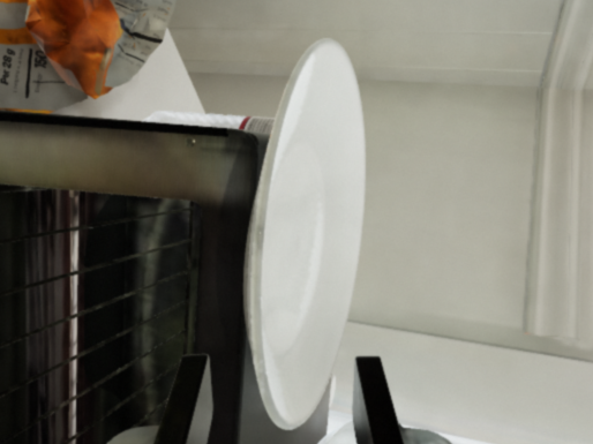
* **the white plate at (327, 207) fingertip range:** 0.158 m.
* **gap fingertips the point at (274, 310):** 0.081 m.
